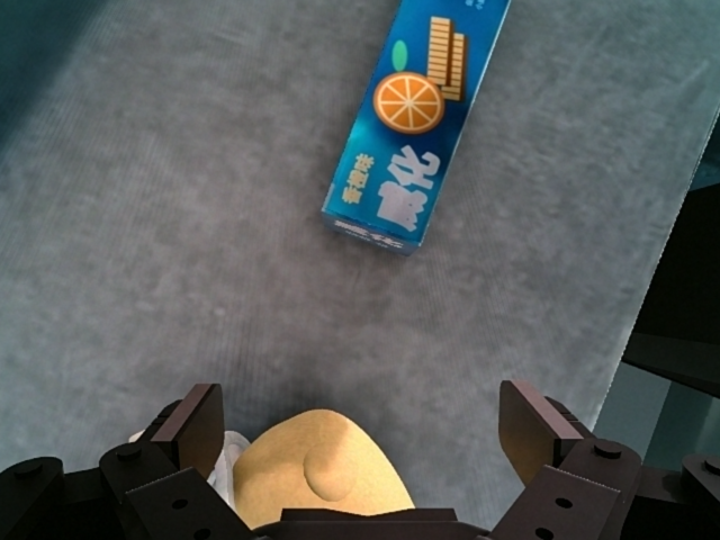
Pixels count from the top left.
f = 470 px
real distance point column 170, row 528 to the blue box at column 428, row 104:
22 cm
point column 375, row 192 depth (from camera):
24 cm
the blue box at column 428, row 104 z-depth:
24 cm
